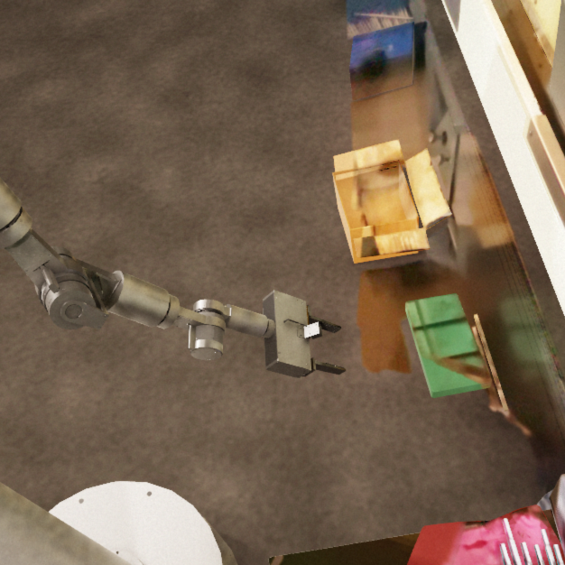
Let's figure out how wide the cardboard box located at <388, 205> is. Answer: 1.0 feet
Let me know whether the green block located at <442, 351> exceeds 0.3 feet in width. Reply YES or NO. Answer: YES
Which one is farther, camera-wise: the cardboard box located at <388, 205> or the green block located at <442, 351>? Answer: The cardboard box
